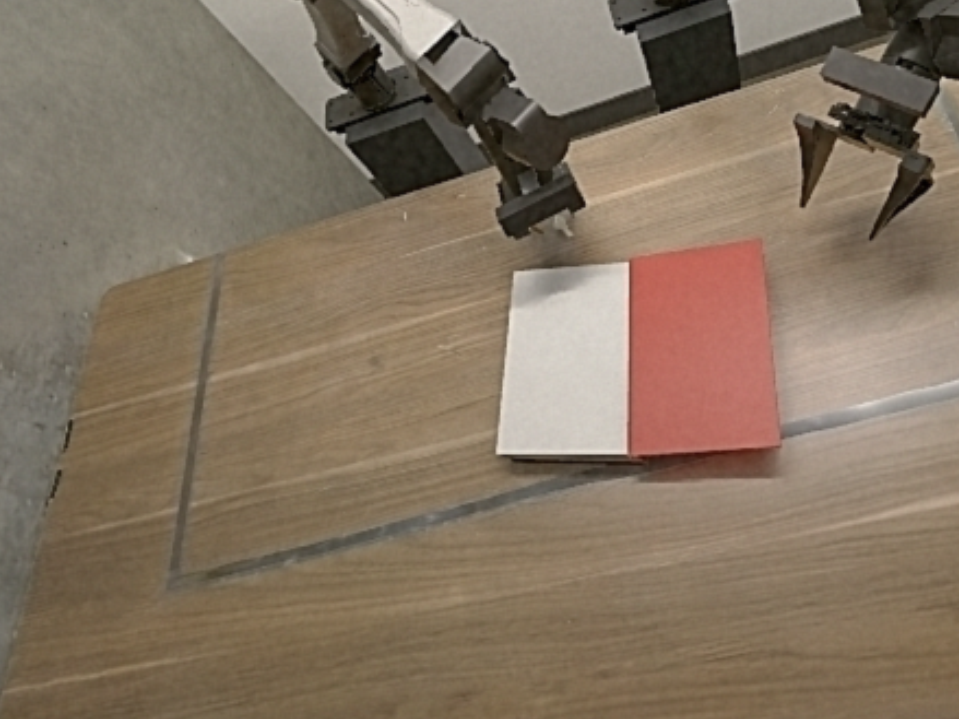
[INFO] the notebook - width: 11.8 inches
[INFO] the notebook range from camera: 29.9 inches
